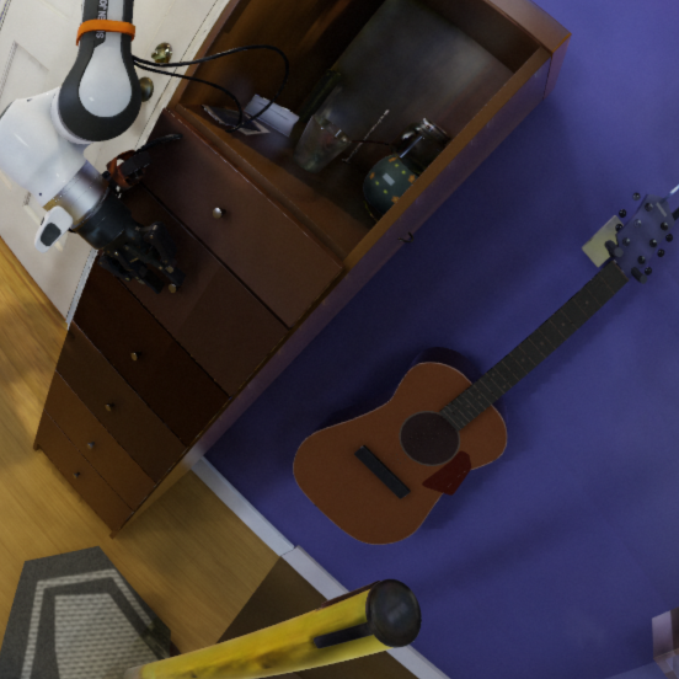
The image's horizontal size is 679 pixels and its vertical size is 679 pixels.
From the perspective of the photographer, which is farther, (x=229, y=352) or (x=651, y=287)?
(x=651, y=287)

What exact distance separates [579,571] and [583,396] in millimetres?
540

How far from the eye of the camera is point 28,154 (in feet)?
1.496

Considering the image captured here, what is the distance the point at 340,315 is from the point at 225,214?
1.688 feet

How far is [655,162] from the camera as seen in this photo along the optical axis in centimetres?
72.0

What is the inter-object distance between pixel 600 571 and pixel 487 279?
33.75 inches

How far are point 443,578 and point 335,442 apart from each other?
63.3cm

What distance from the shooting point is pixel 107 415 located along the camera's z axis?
0.905 metres

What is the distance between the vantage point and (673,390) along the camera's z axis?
84.5 cm

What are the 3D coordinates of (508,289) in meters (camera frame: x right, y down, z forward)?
(0.347, -0.105, 0.928)

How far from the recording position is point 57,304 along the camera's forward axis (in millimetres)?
1510

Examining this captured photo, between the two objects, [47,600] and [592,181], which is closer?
[592,181]

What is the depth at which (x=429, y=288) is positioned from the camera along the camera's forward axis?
0.993 meters

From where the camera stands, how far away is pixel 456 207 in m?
0.909

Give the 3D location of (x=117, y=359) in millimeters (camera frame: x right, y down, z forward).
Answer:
(-418, 34, 825)

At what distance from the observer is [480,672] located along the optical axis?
4.512ft

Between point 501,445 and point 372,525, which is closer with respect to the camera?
point 501,445

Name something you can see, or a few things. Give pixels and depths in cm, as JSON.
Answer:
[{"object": "brown acoustic guitar", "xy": [407, 437], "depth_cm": 96.8}, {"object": "cabinet bottom drawer", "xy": [108, 502], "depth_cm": 105.3}]
